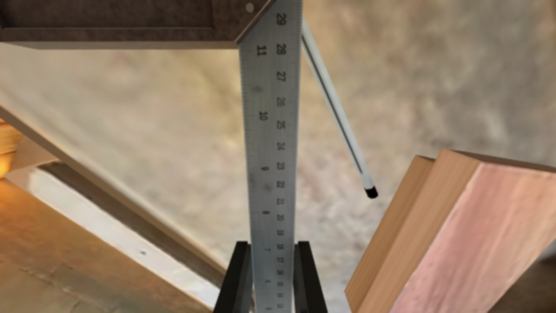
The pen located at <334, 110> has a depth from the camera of 11.6 cm.
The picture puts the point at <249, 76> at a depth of 7.4 cm.
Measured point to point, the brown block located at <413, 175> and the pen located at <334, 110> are 8.1 cm apart.
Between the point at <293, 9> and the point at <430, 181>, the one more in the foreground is the point at <293, 9>.
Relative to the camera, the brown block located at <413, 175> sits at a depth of 13.5 cm.
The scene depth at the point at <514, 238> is 11.0 cm.
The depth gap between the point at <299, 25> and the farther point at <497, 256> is 4.7 cm.
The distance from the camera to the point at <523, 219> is 10.5 cm.
